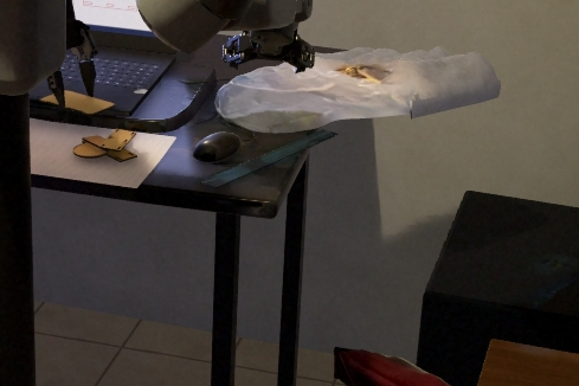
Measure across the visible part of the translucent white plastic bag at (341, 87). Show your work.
True size ≈ 50.1 cm
Opposite edges: (214, 102), (494, 71)
Size in the image = √((494 − 214)² + (102 − 71)²) = 282 px
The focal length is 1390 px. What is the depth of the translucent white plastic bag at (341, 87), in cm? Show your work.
Depth = focal length × true size ÷ size in the image = 1390 × 50.1 ÷ 282 = 246.9 cm
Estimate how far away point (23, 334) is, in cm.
203.4
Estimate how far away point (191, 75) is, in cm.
249.7
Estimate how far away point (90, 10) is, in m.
2.563
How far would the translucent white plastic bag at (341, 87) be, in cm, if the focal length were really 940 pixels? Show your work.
Depth = focal length × true size ÷ size in the image = 940 × 50.1 ÷ 282 = 167.0 cm
